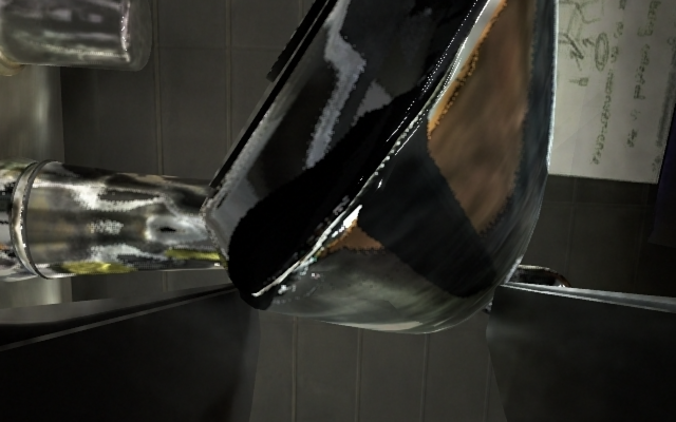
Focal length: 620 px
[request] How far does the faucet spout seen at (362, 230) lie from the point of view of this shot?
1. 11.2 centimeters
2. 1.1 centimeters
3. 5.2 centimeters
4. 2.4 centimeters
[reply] 3. 5.2 centimeters
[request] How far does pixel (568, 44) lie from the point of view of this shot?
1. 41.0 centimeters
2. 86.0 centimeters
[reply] 1. 41.0 centimeters
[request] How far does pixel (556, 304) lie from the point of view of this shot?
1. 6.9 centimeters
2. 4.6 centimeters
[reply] 1. 6.9 centimeters
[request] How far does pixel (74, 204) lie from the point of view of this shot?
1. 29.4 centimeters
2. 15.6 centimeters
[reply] 1. 29.4 centimeters
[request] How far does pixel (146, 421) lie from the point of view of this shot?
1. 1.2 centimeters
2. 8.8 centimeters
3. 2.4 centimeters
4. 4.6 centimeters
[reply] 4. 4.6 centimeters
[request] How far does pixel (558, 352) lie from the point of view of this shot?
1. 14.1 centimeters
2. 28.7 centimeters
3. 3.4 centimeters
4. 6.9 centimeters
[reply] 4. 6.9 centimeters
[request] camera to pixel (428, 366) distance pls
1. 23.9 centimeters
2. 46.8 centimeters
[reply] 2. 46.8 centimeters
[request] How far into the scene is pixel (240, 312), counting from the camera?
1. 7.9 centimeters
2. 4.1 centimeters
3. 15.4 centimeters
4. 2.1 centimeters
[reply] 1. 7.9 centimeters
